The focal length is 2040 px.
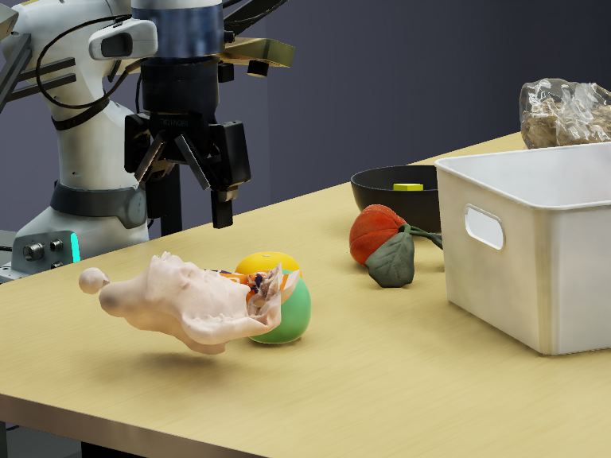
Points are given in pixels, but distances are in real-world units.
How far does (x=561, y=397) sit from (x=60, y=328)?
23.64 inches

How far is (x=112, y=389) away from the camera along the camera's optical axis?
6.698ft

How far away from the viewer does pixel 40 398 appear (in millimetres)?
2018

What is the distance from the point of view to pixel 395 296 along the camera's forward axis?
7.732ft

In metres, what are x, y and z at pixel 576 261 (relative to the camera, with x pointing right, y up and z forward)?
(0.276, -0.033, 2.078)

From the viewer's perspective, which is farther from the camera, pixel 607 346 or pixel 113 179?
pixel 113 179

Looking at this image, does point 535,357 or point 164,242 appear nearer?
point 535,357

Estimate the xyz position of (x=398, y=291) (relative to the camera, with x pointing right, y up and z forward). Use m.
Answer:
(0.108, -0.073, 2.381)

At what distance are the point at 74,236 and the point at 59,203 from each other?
0.06 meters

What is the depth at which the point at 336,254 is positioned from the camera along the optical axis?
100.99 inches

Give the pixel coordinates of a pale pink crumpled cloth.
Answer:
[208, 295]

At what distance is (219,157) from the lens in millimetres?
1977

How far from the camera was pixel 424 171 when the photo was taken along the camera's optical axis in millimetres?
2759

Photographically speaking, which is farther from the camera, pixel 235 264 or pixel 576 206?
pixel 235 264

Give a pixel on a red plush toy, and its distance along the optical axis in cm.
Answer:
(386,237), 246.1 cm

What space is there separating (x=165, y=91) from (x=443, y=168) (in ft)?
1.42

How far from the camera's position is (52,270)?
2529mm

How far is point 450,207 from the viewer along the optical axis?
2270mm

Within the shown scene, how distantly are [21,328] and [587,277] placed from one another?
2.082 ft
